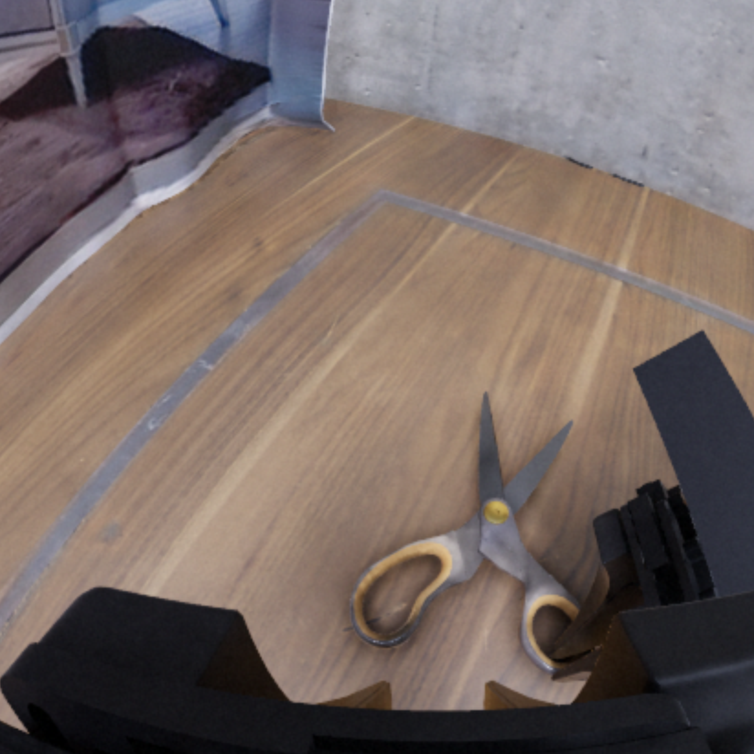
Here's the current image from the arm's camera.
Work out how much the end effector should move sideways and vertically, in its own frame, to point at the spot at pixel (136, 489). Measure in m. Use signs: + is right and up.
[-0.196, -0.023]

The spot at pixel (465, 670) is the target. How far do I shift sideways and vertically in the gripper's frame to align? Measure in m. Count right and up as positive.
[0.013, -0.090]

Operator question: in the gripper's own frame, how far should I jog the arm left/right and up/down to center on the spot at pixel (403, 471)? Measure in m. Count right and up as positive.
[-0.023, -0.018]

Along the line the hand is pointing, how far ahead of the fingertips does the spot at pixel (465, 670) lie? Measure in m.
0.090

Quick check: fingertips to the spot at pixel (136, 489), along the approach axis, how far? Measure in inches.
6.1

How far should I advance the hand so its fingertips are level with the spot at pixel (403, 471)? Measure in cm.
19.0

